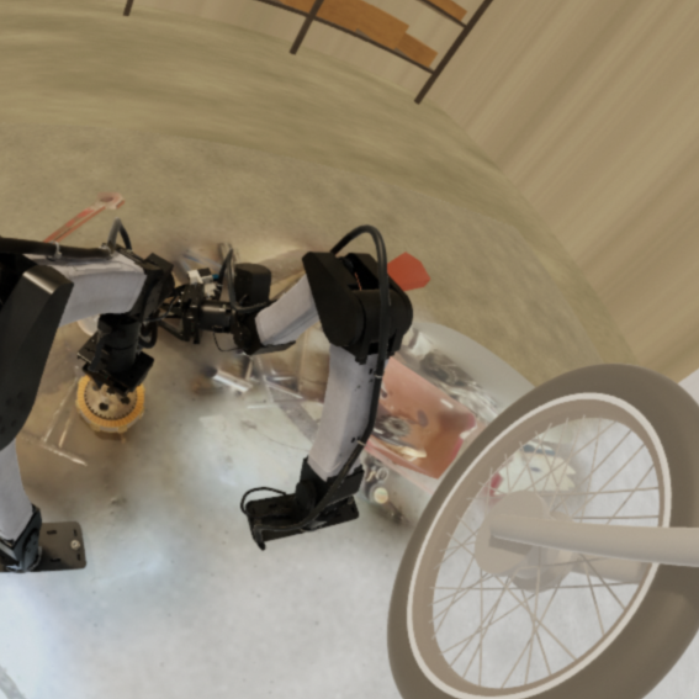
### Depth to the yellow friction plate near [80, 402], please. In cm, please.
54.8

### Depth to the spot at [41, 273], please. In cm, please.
19.7

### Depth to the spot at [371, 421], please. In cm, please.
51.0

